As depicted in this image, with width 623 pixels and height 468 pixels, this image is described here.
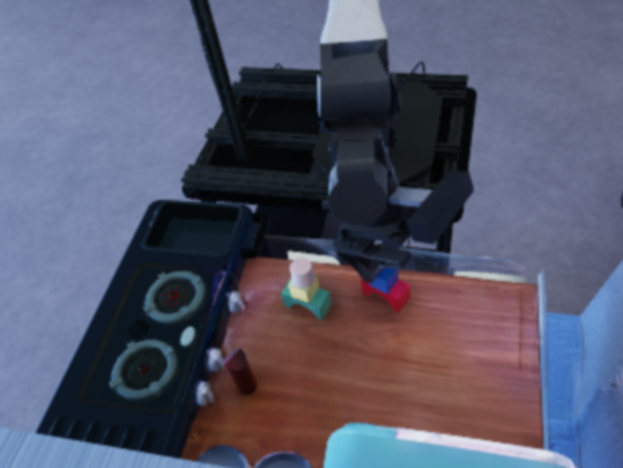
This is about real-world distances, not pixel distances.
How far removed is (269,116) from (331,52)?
0.60m

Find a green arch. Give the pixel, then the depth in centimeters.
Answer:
[321, 296], 76.6 centimeters

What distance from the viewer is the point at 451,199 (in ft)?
1.91

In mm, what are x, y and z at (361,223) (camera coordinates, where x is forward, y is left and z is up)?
(562, -50, 10)

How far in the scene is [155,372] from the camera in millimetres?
706

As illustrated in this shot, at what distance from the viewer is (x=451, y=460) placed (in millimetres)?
483

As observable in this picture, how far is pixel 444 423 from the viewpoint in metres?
0.66

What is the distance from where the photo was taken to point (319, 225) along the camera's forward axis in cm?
119.0

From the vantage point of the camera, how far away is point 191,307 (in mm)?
760

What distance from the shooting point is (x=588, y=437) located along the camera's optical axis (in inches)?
33.18

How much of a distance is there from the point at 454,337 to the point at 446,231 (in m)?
0.28

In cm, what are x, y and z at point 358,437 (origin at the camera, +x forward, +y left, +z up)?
(51.0, -4.3, -18.7)

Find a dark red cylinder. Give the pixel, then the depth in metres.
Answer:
(244, 385), 0.696 metres

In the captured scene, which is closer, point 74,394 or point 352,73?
point 352,73

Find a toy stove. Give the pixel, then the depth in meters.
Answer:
[113,405], 0.684 meters

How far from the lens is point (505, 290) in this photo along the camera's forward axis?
77.1 centimetres

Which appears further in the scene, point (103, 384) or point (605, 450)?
point (605, 450)

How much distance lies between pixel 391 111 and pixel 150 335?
428mm

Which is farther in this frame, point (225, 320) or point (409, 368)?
point (225, 320)

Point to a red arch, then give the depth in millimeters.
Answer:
(397, 296), 748 millimeters

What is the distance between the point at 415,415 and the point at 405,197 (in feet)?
0.87
